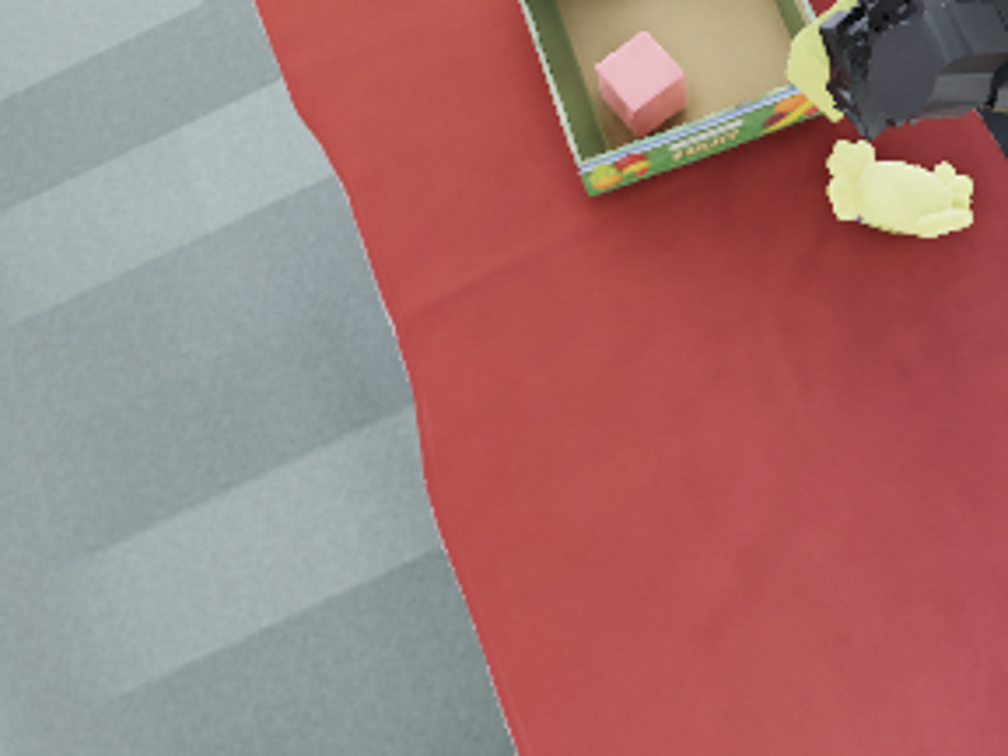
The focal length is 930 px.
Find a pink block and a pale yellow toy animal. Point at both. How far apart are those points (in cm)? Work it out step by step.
Pink block: at (652, 82), depth: about 85.0 cm
Pale yellow toy animal: at (901, 201), depth: about 80.0 cm
Gap across the image: about 23.9 cm
Depth gap = 85.0 - 80.0 = 5.0 cm
Total distance = sqrt(gap across the image^2 + depth gap^2) = sqrt(23.9^2 + 5.0^2) = 24.4 cm
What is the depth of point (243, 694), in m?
1.56
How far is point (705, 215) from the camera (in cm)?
87.8
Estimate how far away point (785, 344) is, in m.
0.83
